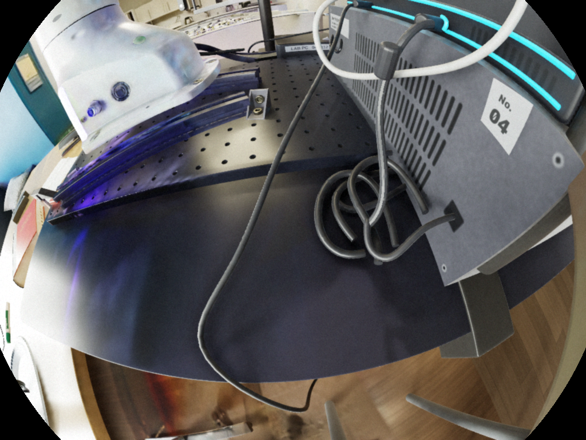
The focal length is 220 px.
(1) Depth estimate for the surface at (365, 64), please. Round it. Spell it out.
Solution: Seven inches.
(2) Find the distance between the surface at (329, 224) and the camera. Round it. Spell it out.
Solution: Six inches.
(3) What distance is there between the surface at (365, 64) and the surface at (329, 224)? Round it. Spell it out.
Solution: Seven inches.
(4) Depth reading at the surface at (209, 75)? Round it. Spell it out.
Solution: Seven inches.
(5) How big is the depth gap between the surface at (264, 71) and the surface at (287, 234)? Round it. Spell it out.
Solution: Six inches.
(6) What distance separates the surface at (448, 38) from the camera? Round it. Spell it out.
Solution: Three inches.
